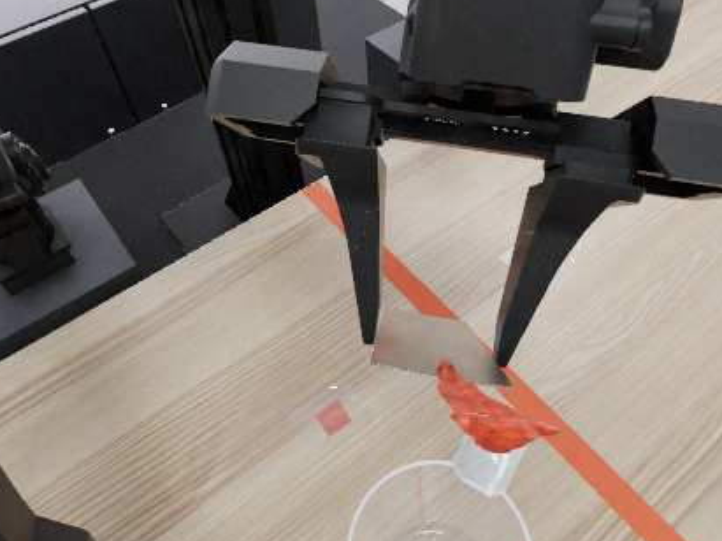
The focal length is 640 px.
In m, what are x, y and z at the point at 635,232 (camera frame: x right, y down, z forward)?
(0.237, -0.034, 0.547)

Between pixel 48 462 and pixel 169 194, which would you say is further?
pixel 169 194

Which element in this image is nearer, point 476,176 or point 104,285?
point 104,285

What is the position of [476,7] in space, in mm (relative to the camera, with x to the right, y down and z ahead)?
(29, -65, 152)

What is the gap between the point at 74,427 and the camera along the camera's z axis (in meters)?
0.48

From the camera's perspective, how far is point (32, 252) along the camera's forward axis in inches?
20.85

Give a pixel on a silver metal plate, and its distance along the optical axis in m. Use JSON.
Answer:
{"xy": [447, 346], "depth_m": 0.247}

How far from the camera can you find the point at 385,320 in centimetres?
29.3

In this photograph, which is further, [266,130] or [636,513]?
[636,513]

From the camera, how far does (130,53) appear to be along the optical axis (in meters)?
1.03

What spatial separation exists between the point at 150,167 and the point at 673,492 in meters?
0.82

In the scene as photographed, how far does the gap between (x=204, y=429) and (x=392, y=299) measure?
174 millimetres

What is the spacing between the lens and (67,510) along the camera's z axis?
1.447 ft

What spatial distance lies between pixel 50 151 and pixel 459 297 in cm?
83.3

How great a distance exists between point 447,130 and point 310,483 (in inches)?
11.55

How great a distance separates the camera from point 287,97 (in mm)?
208

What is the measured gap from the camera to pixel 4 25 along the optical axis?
3.032 feet

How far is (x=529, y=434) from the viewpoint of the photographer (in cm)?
13.5
